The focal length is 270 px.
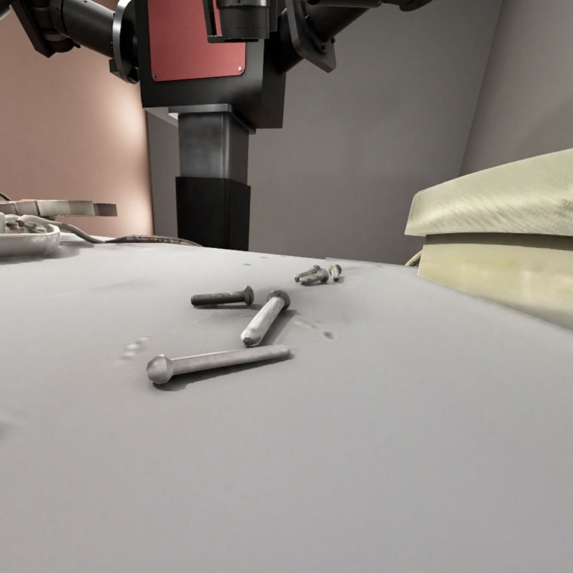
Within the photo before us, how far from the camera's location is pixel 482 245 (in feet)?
0.383

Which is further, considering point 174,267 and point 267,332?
point 174,267

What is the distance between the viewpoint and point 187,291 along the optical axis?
90 millimetres

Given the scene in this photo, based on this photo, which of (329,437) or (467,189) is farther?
(467,189)

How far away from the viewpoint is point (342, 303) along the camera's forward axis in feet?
0.298

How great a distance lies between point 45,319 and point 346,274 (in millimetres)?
123

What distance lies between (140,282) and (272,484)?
90mm

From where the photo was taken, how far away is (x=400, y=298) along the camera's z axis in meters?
0.103

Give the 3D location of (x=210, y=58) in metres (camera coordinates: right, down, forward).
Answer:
(-0.167, -0.486, 0.597)

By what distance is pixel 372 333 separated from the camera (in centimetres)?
6.7

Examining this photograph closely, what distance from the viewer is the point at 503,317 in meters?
0.090

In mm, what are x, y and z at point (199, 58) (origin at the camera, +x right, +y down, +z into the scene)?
(-192, -491, 602)

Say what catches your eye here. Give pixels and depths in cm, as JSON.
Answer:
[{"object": "white electrical housing", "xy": [5, 239], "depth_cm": 11.2}]

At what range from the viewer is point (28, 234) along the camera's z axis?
0.119m

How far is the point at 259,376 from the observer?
0.145 ft

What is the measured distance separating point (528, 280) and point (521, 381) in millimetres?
64

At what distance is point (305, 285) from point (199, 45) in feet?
2.408

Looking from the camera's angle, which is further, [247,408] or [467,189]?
[467,189]
